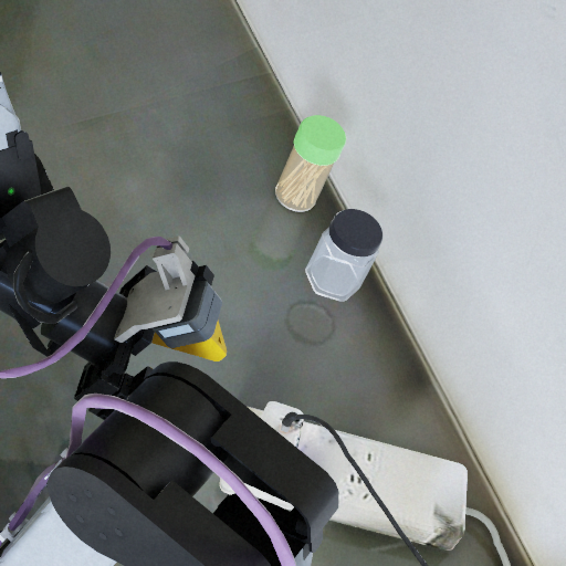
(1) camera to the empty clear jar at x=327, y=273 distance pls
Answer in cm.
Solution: 139.0cm
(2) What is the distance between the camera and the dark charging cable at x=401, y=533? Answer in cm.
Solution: 117.0cm
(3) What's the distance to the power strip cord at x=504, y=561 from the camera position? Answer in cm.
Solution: 128.5cm
